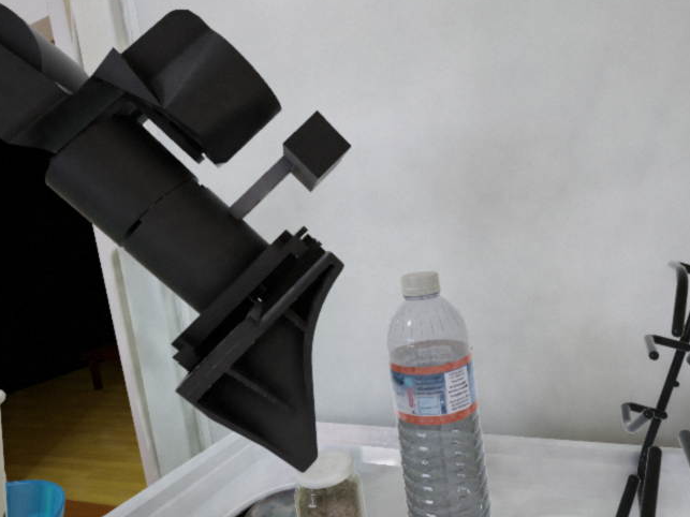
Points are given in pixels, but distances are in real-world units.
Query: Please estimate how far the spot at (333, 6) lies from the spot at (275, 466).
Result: Around 19.3 inches, point to point.
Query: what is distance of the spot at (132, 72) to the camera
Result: Estimated at 9.9 inches.
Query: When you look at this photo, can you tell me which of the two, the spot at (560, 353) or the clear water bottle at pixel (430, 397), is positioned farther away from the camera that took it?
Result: The spot at (560, 353) is the more distant one.
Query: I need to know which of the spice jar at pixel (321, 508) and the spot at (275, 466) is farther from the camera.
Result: My answer is the spot at (275, 466).
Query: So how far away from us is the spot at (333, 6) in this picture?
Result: Roughly 19.7 inches.
